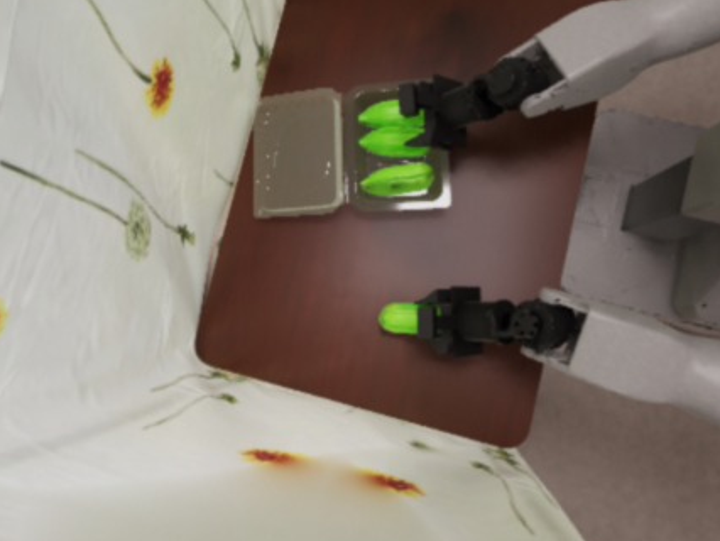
From this vantage point, how far off is the spot at pixel (391,230) (centimeters)?
=> I'd say 96.0 cm.
Between the clear plastic box at (308,137) and the green bitter melon at (384,180), how far is it (centimeters)?
=> 16.7 cm or so.
So how far away from us is the clear plastic box at (308,137) in this picture (centimeters)?
=> Approximately 96.6 cm.
Tell me the distance between the camera and the spot at pixel (580,234). Answer in centimeters.
=> It's about 140.2 cm away.
Compute the depth of the green bitter melon at (384,180) in camera coordinates. Answer in centimeters.
=> Close to 92.0 cm.
